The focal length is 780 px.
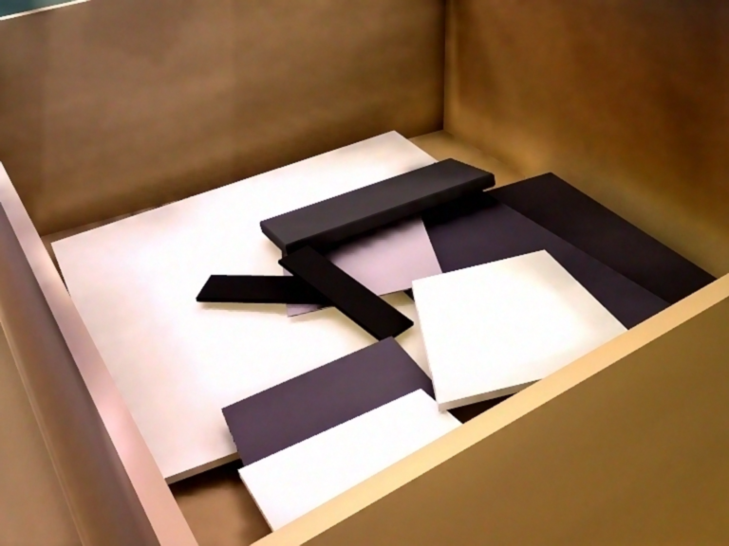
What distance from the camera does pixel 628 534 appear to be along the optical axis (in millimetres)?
107

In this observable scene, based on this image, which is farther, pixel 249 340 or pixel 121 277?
pixel 121 277

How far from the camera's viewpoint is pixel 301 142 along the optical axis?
0.286 metres

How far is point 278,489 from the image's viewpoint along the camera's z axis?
0.458 ft

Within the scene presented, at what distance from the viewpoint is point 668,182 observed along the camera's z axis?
221 mm

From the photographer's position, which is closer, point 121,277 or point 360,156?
point 121,277

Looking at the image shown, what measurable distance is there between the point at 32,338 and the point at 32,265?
1.22 inches

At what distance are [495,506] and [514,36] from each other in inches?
8.08

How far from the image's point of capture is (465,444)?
3.10 inches

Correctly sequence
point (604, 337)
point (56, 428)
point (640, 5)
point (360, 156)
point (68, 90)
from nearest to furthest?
1. point (56, 428)
2. point (604, 337)
3. point (640, 5)
4. point (68, 90)
5. point (360, 156)

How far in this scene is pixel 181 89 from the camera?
25.2 cm

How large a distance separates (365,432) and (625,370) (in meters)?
0.070

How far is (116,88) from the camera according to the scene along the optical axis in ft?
0.791

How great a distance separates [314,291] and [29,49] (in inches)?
4.42

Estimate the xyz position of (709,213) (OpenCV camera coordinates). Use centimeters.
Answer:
(9.4, -1.6, 21.1)

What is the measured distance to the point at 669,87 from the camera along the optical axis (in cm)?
21.2

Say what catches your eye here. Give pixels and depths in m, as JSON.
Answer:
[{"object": "black strip", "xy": [340, 294], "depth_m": 0.189}]

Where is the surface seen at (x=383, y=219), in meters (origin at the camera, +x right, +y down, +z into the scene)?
(0.005, -0.014, 0.210)
